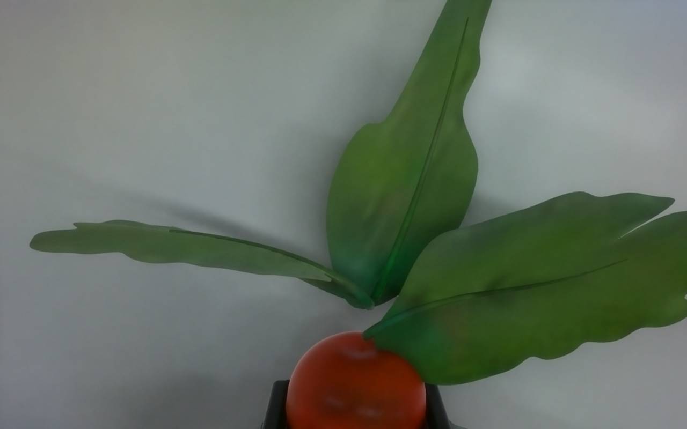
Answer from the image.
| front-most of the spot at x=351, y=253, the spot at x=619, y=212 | the spot at x=619, y=212 |
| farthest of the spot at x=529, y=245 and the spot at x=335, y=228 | the spot at x=335, y=228 |
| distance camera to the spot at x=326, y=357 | 15.6 cm |
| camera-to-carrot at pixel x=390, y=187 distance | 15.8 cm |
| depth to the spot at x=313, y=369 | 15.4 cm |
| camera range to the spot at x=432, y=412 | 16.0 cm |
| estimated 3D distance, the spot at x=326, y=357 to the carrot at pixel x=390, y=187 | 5.2 cm |
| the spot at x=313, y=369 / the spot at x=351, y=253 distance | 3.4 cm |
